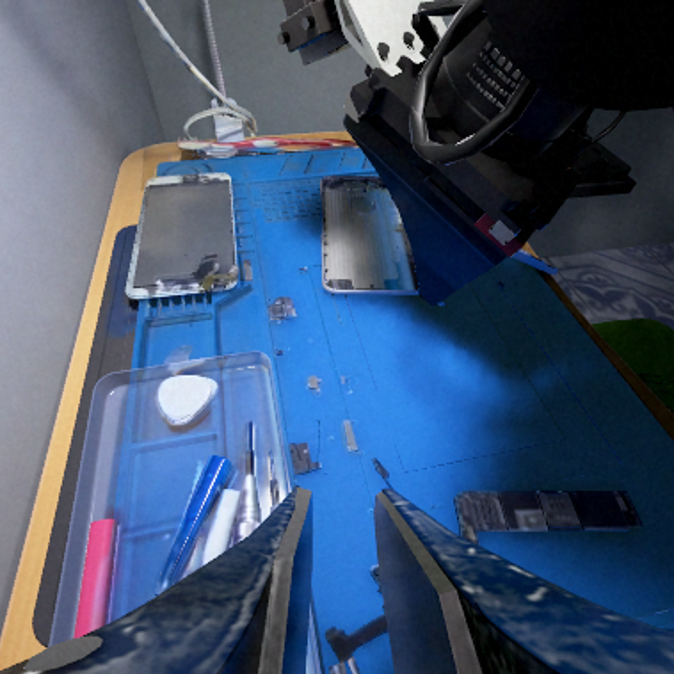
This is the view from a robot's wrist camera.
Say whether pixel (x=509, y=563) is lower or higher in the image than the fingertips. lower
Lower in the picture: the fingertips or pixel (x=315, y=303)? the fingertips
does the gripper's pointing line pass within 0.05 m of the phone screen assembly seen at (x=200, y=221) no
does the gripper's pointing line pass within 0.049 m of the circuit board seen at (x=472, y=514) no
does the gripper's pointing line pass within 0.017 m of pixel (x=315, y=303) no
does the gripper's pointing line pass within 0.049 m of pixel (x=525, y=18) no
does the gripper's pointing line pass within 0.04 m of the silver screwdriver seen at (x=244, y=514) no
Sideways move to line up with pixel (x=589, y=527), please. 12.2 cm right
